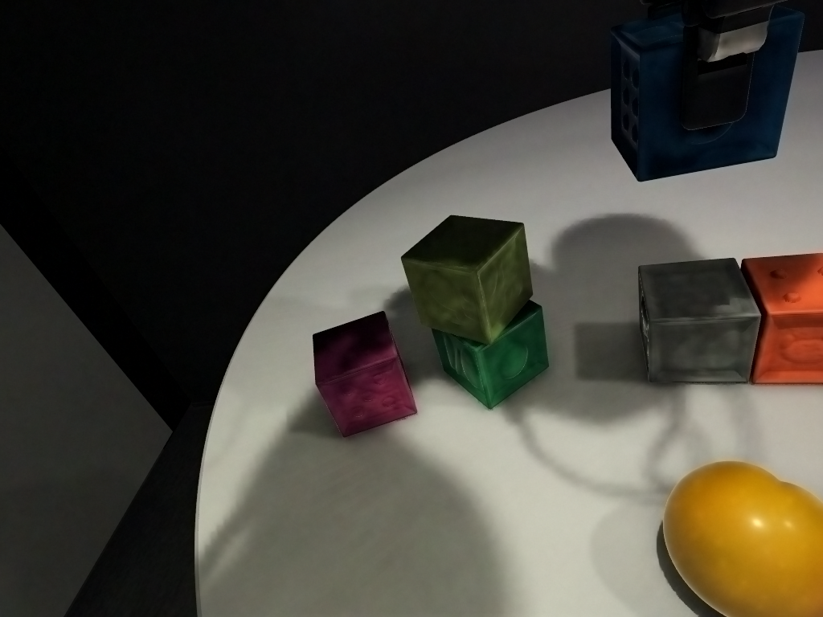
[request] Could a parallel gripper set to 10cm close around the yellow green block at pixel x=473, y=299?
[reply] Yes.
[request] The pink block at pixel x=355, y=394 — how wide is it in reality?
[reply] It's about 5.5cm across.
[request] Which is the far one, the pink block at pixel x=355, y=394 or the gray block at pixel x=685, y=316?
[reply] That would be the pink block.
